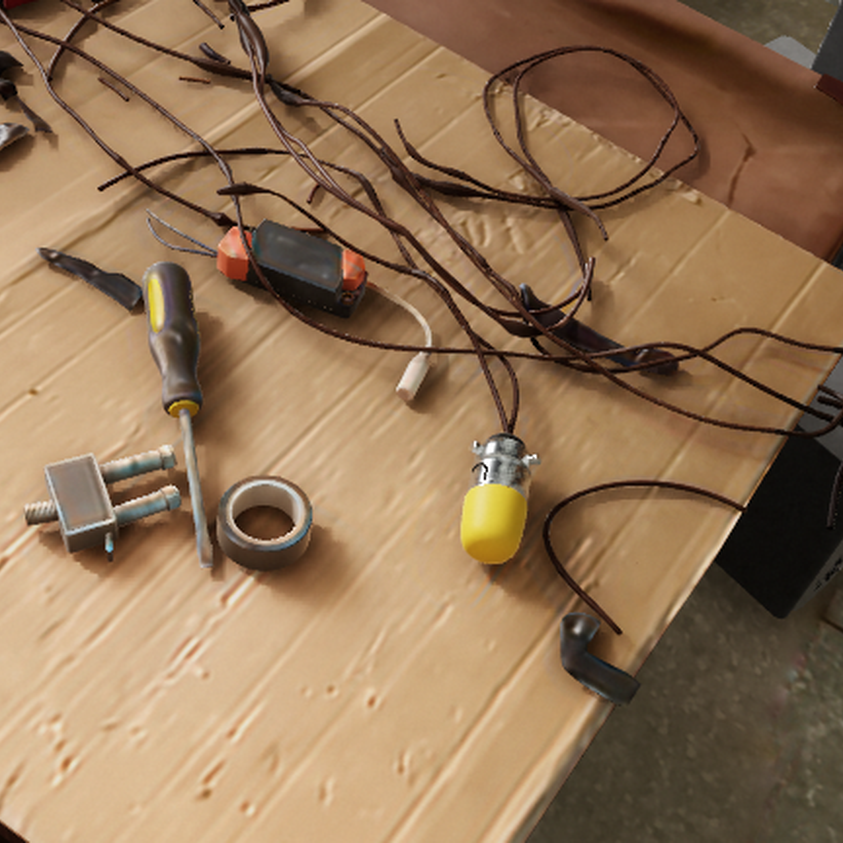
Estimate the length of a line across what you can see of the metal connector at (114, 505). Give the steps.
True size ~ 6.6 cm
Edges: (25, 515), (181, 498)
Size in the image = sqrt((181 - 25)**2 + (515 - 498)**2) = 157 px
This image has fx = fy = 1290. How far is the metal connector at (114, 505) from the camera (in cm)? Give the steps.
Depth = focal length * true size / size in the image = 1290 * 6.6 / 157 = 54.2 cm
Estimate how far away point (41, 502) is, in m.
0.582
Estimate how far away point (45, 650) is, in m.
0.538
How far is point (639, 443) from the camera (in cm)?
66.9
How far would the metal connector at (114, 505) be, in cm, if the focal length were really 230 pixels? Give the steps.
Depth = focal length * true size / size in the image = 230 * 6.6 / 157 = 9.7 cm
